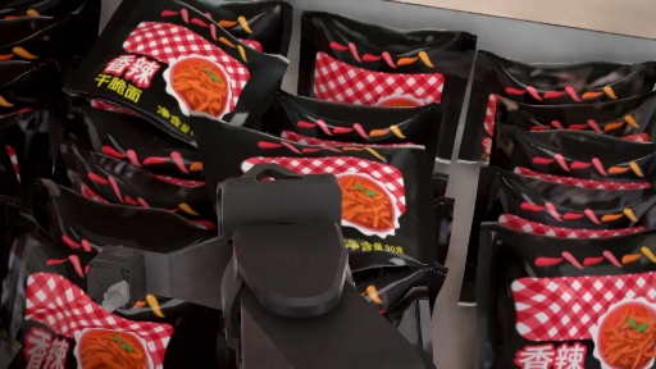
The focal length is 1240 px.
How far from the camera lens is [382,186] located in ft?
2.824

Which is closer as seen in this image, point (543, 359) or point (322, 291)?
point (322, 291)

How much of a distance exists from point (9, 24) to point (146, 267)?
1.145ft

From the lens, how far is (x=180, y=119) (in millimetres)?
893

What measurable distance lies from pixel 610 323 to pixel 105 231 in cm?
36.2

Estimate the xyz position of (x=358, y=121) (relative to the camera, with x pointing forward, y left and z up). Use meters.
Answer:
(0.933, -0.023, 0.048)

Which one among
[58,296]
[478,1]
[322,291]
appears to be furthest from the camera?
[58,296]

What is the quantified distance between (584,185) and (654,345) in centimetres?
12.7

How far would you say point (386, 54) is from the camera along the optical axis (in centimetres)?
96.4

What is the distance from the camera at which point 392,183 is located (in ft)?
2.842

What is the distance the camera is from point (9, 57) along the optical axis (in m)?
0.950

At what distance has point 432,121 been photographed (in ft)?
3.098

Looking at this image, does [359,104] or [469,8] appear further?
[359,104]

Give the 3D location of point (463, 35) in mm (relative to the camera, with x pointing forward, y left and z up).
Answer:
(957, -104, 115)

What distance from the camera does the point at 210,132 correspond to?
0.868 m

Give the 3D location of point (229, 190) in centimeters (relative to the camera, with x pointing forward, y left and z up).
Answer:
(66.6, 5.2, -0.3)

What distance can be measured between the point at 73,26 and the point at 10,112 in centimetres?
8.3

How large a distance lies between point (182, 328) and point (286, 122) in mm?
186

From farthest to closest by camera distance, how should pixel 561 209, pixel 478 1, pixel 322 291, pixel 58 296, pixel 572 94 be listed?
pixel 572 94, pixel 561 209, pixel 58 296, pixel 322 291, pixel 478 1

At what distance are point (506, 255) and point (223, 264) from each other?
284 millimetres

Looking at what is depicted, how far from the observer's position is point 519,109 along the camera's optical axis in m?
0.956

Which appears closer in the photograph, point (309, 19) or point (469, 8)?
point (469, 8)

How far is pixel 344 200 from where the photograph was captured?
0.843 meters
